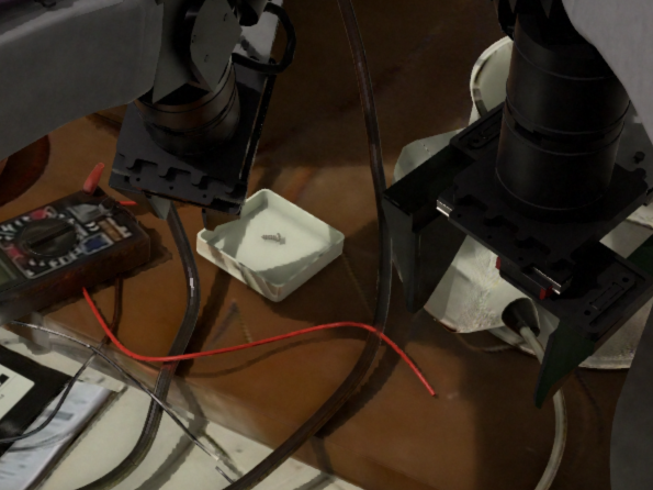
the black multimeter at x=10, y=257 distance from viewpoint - 86 cm
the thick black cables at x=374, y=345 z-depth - 84 cm
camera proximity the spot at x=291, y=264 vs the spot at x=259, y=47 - The spot at x=259, y=47
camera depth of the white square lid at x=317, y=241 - 94 cm
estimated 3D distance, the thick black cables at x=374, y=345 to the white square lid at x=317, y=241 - 13 cm
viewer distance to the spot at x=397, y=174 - 88 cm
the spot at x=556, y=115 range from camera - 57 cm
